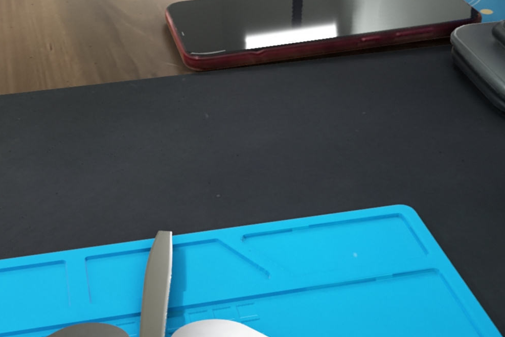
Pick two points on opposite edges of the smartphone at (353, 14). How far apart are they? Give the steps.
Physical size ≈ 16.2 cm
Edges: (173, 38), (464, 0)
Size in pixels = √((464 − 173)² + (38 − 0)²) = 293 px
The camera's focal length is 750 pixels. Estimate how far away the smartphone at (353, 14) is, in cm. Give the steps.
Distance = focal length × physical size / size in pixels = 750 × 16.2 / 293 = 41.5 cm
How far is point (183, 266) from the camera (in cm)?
25.8
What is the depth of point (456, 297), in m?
0.24
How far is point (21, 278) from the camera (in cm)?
25.6
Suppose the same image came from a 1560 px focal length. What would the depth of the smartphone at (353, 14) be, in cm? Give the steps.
Distance = focal length × physical size / size in pixels = 1560 × 16.2 / 293 = 86.3 cm
